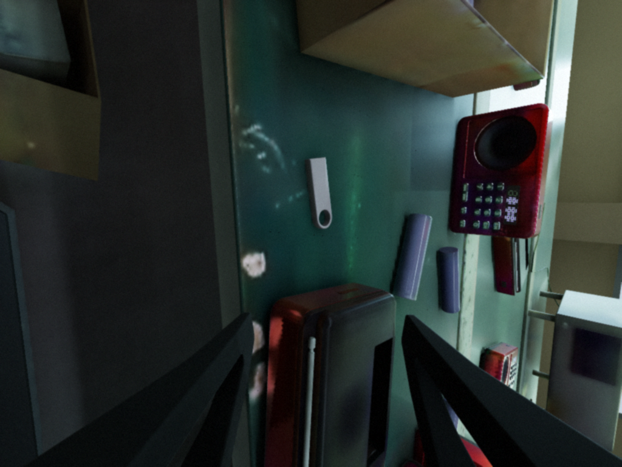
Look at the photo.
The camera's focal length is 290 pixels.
gripper tip distance to the loose battery located at (450, 267): 206 millimeters
measured fingertip distance to the radio located at (320, 334): 17 millimeters
left or right from the jaws to the surface at (240, 48): left
left-right and up-down from the gripper's centerline to the usb stick located at (322, 188): 3 millimeters left and 32 millimeters up
